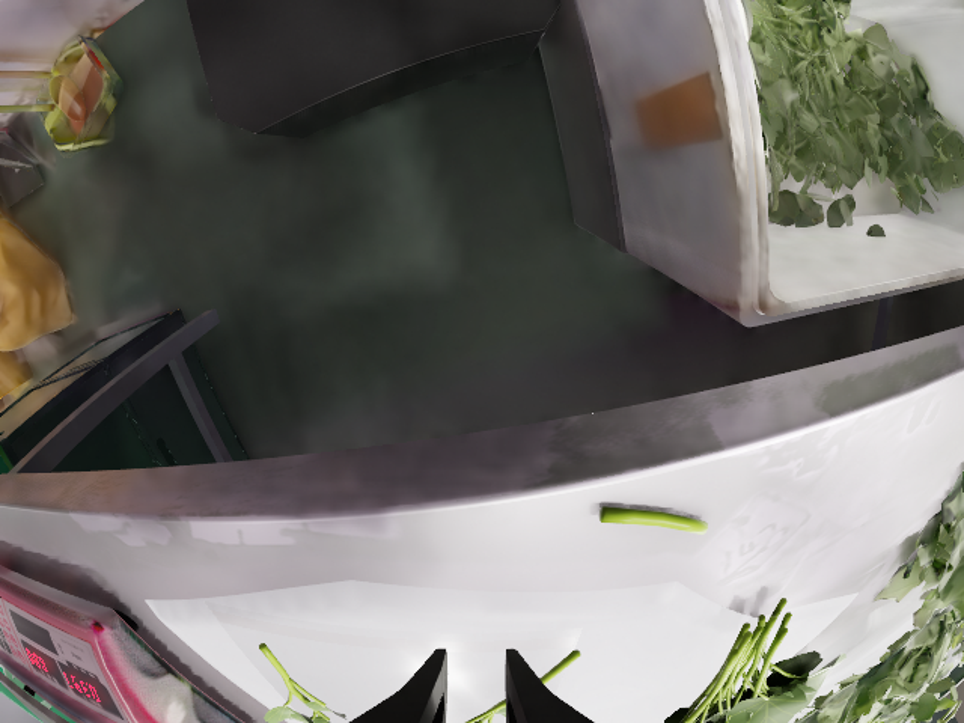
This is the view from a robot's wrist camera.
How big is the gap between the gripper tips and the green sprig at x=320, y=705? about 19.5cm
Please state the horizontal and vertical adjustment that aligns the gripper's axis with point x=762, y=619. right by 16.0cm and down by 5.6cm
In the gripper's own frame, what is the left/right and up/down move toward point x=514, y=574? right by 1.5cm and up by 0.2cm
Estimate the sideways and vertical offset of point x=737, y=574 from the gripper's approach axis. right by 13.4cm and down by 2.1cm
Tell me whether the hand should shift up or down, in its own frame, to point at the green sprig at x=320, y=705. down
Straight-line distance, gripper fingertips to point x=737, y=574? about 15.1cm
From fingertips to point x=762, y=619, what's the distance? about 18.0cm
